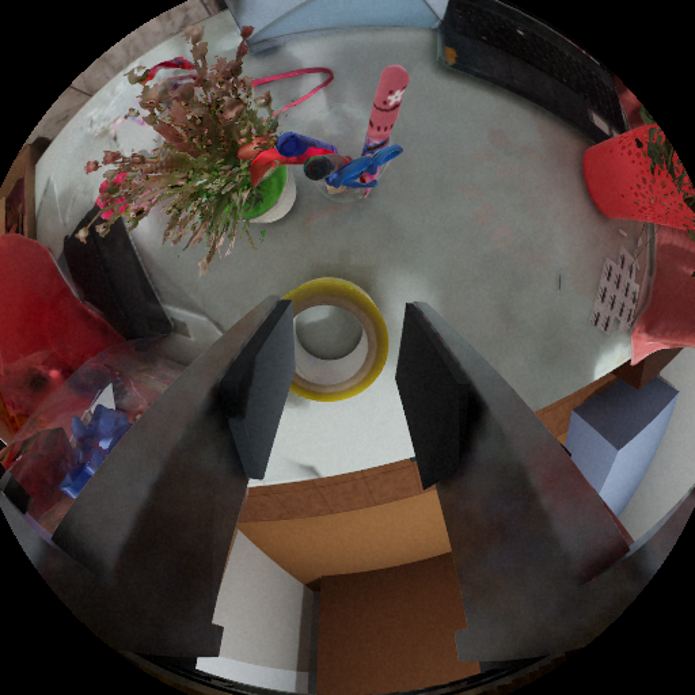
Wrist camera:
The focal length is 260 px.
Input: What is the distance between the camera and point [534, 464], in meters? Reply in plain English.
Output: Seen from the camera, point [534, 464] lies at a depth of 0.021 meters.
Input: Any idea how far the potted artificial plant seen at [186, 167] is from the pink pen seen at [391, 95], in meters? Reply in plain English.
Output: The straight-line distance between the potted artificial plant seen at [186, 167] and the pink pen seen at [391, 95] is 0.135 meters.
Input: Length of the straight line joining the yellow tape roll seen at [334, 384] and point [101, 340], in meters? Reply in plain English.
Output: The distance separating the yellow tape roll seen at [334, 384] and point [101, 340] is roughly 0.304 meters.
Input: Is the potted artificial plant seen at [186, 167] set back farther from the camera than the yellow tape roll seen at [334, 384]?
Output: no
